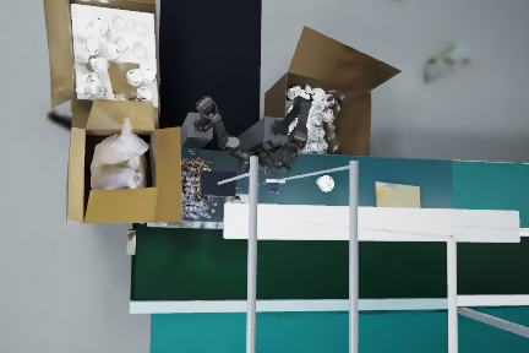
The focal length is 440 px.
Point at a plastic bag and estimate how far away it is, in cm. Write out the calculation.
Location: (126, 167)
Edges: (94, 153), (144, 153)
Size in pixels = 144 - 94 = 50 px
True size ~ 26.9 cm
Depth = focal length * true size / size in pixels = 440 * 26.9 / 50 = 236.7 cm
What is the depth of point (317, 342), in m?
2.481
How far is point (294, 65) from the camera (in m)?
2.781
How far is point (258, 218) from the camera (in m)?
1.622
